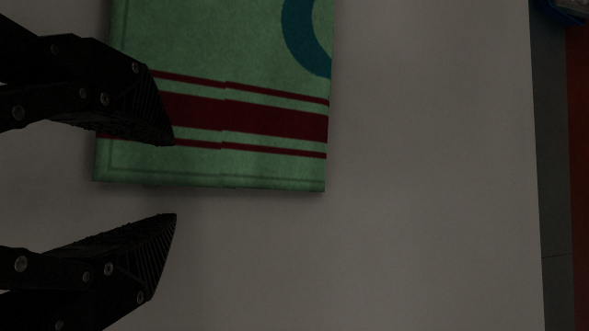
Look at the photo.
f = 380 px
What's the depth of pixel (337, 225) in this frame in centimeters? About 27.9 cm
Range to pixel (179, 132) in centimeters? About 22.3 cm
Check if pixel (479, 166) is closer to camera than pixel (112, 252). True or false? False
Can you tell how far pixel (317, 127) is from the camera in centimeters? About 26.3 cm
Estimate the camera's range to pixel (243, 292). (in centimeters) About 24.7 cm
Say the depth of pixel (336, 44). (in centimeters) About 28.2 cm
